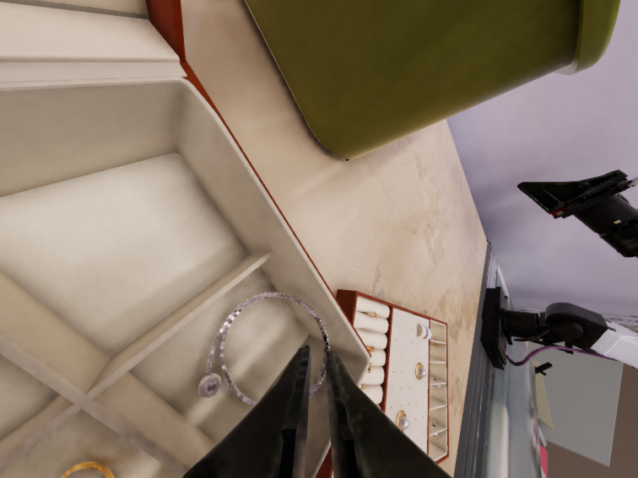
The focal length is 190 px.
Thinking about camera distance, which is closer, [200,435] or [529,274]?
[200,435]

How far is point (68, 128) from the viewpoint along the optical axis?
0.065 metres

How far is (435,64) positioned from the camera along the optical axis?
4.13 inches

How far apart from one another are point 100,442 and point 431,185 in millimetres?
485

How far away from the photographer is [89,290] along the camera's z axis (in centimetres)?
8.5

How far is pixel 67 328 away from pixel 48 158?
2.68 inches

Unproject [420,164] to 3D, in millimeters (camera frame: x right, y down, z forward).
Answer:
(195, -141, 366)

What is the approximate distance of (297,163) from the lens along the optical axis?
0.178 meters

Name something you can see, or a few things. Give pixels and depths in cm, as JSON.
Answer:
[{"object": "gold ring", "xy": [97, 467], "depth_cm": 7.8}, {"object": "silver bracelet", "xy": [210, 384], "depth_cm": 9.3}]

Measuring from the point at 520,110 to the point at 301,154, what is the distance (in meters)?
0.645

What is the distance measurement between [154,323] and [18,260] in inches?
2.13

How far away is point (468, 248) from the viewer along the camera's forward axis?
48.9 cm

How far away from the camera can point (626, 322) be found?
558 mm

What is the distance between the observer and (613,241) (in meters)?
0.351

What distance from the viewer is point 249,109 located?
0.507ft

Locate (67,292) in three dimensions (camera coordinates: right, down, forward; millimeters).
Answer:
(-109, 24, 81)

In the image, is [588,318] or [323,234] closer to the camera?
[323,234]

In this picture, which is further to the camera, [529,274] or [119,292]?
[529,274]
